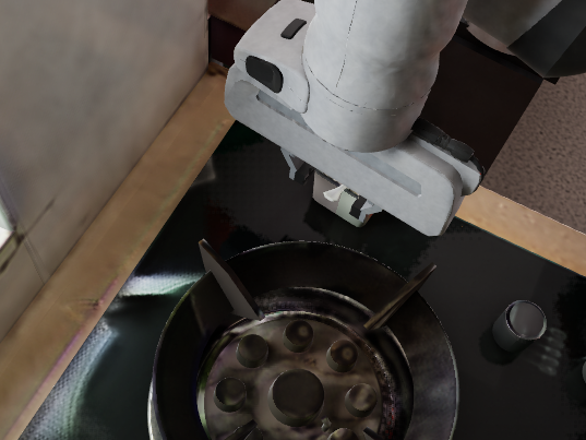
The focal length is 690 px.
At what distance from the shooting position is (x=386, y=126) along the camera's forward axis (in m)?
0.453

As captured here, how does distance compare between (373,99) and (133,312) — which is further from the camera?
(133,312)

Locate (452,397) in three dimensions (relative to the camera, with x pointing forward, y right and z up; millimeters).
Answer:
(532, 127, -141)

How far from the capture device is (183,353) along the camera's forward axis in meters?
0.541

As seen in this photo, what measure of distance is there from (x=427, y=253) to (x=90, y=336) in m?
0.310

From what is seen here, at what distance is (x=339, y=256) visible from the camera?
0.590 meters

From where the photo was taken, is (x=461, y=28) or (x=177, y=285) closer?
(x=177, y=285)

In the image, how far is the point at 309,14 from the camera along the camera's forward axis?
492 mm

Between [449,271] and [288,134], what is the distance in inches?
8.42

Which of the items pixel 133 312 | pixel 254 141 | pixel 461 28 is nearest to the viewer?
pixel 133 312

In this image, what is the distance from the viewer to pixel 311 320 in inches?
23.29

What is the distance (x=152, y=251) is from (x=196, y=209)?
0.193 feet

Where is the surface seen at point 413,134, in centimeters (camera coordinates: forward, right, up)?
(48.4, 8.4, 5.9)

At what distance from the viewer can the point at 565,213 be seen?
1.658 m

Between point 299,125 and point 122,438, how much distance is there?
0.276m

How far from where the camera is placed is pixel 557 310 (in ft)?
2.082

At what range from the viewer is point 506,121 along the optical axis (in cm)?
87.1
